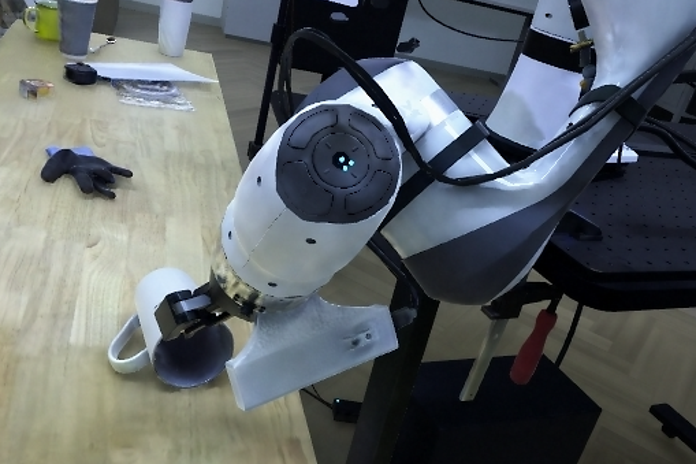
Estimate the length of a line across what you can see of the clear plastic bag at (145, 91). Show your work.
Real span ≈ 15.0 cm
Endpoints: (113, 88), (184, 96)
Apparent span = √((184 - 113)² + (96 - 88)²) = 71 px
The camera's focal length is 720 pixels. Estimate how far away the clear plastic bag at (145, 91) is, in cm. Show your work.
Distance from the camera = focal length · real span / apparent span = 720 · 15.0 / 71 = 152.1 cm
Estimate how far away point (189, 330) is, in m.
0.635
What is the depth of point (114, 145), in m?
1.280
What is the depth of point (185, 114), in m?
1.530
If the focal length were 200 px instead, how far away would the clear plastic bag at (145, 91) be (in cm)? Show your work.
Distance from the camera = focal length · real span / apparent span = 200 · 15.0 / 71 = 42.3 cm
